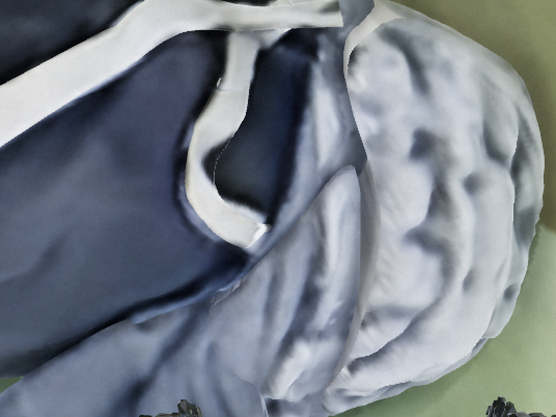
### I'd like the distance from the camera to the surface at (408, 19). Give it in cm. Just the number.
23.7

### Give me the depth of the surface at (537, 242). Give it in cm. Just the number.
27.6

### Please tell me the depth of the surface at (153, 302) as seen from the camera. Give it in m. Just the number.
0.276

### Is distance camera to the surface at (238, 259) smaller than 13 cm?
No

